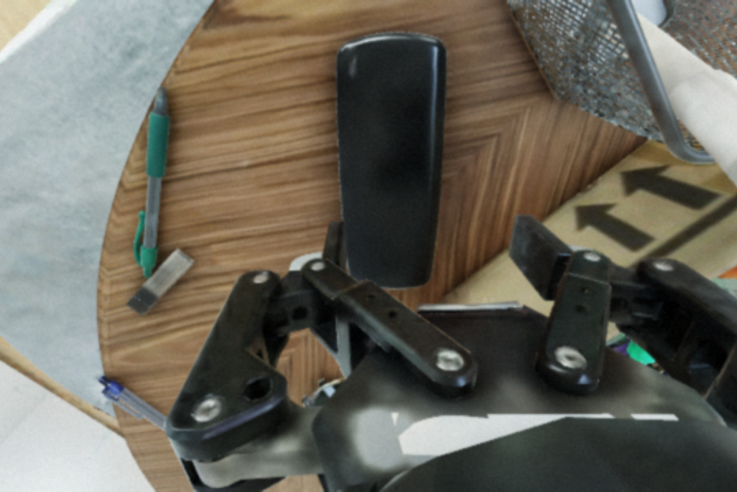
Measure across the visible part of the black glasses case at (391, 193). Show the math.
Actual size ≈ 15.5 cm
Endpoints: (391, 32), (391, 289)
Size in the image = 289 - 32 = 257 px
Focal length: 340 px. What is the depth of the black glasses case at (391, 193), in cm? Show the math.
Depth = focal length * actual size / size in the image = 340 * 15.5 / 257 = 20.5 cm
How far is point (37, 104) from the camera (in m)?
0.684
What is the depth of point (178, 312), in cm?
28.6
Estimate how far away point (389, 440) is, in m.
0.063
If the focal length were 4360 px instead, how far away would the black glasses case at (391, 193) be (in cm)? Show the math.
Depth = focal length * actual size / size in the image = 4360 * 15.5 / 257 = 263.0 cm
